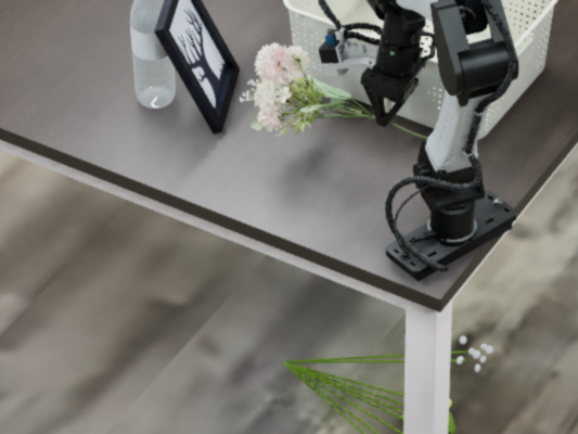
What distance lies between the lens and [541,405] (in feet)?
15.810

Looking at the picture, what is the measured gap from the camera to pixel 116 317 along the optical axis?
16.415 ft

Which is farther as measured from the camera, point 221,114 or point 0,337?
point 0,337

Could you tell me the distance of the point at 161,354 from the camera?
4.930m

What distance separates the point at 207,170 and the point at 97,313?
0.938 meters

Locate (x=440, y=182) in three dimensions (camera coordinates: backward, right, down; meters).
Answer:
(-3.854, 0.211, -0.047)

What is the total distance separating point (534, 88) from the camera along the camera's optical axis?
4.266 meters

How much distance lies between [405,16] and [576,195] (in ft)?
4.610

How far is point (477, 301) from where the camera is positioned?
502.0 centimetres

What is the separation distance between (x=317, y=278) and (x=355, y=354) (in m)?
0.211

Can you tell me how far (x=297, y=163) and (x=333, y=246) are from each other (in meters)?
0.193

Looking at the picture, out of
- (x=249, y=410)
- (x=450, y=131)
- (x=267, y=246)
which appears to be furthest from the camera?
(x=249, y=410)

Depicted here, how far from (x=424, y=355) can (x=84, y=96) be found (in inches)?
26.83

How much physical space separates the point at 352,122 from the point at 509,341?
0.865 m

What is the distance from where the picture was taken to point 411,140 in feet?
13.710

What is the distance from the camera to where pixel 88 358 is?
4924 millimetres

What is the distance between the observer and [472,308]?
5.006 metres

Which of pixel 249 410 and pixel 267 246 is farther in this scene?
pixel 249 410

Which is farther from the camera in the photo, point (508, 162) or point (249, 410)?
point (249, 410)

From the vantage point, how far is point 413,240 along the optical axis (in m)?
3.953

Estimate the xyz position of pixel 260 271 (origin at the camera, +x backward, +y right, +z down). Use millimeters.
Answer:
(-5089, -52, 100)

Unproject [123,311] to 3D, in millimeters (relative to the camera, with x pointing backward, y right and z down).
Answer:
(-5014, -299, 171)

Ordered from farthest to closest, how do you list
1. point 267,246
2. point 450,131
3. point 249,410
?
point 249,410 > point 267,246 > point 450,131
